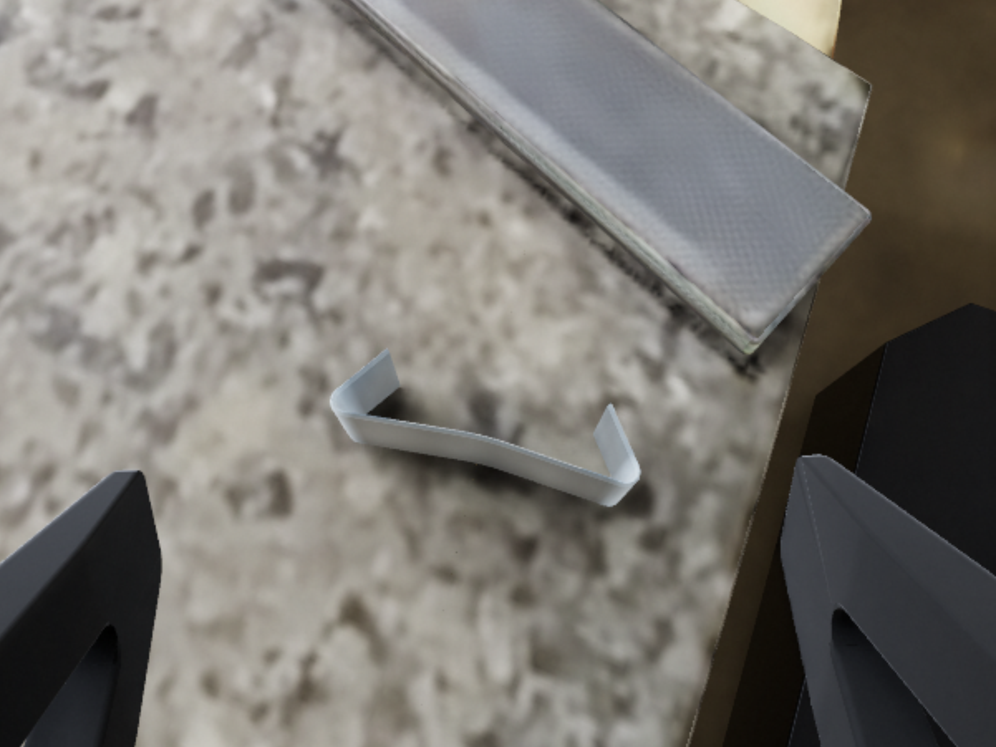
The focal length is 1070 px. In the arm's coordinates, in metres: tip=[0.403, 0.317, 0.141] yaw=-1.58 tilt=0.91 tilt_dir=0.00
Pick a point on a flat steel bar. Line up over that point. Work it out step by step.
Flat steel bar: pixel (711, 249)
Where the gripper would land: (476, 557)
Error right in the picture ≈ 0.042 m
Error up in the picture ≈ 0.049 m
Picture right, in the arm's axes = (cos(yaw), sin(yaw)) = (cos(-1.58), sin(-1.58)) = (-0.009, -1.000)
Picture up, in the arm's axes = (-sin(yaw), cos(yaw)) = (1.000, -0.009)
Move = error right × picture right + error up × picture up = 0.042 × (-0.009, -1.000) + 0.049 × (1.000, -0.009) = (0.049, -0.042) m
New position = tip + move = (0.403, 0.317) + (0.049, -0.042) = (0.452, 0.275) m
Length of the move = √(0.049² + (-0.042)²) = 0.065 m
Lined up before the move (within 0.02 m)? 0.065 ≥ 0.02, so no
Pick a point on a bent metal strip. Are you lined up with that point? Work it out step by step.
Bent metal strip: pixel (372, 428)
Where the gripper would land: (476, 557)
Error right in the picture ≈ -0.015 m
Error up in the picture ≈ 0.019 m
Picture right, in the arm's axes = (cos(yaw), sin(yaw)) = (cos(-1.58), sin(-1.58)) = (-0.009, -1.000)
Picture up, in the arm's axes = (-sin(yaw), cos(yaw)) = (1.000, -0.009)
Move = error right × picture right + error up × picture up = -0.015 × (-0.009, -1.000) + 0.019 × (1.000, -0.009) = (0.019, 0.015) m
New position = tip + move = (0.403, 0.317) + (0.019, 0.015) = (0.422, 0.332) m
Length of the move = √(0.019² + 0.015²) = 0.024 m
Lined up (within 0.02 m)? 0.024 ≥ 0.02, so no
